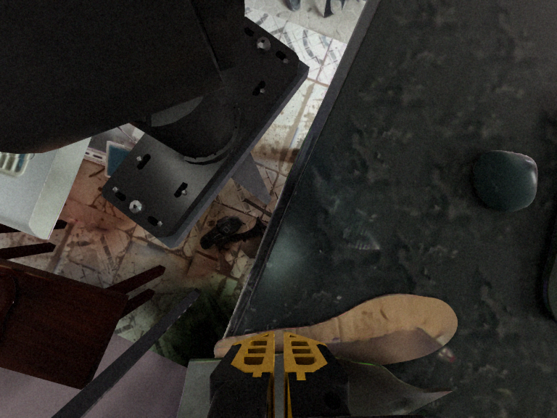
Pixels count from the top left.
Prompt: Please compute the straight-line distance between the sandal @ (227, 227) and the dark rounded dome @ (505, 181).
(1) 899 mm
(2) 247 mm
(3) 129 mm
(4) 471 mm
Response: (1) 899 mm

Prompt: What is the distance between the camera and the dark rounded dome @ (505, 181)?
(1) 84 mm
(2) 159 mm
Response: (2) 159 mm

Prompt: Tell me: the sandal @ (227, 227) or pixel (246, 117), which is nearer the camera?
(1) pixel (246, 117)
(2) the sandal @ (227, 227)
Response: (1) pixel (246, 117)

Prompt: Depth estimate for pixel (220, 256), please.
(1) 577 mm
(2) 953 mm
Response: (2) 953 mm

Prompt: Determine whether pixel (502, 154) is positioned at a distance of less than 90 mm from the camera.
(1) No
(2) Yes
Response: (1) No

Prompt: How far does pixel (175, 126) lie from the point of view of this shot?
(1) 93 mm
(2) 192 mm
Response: (1) 93 mm

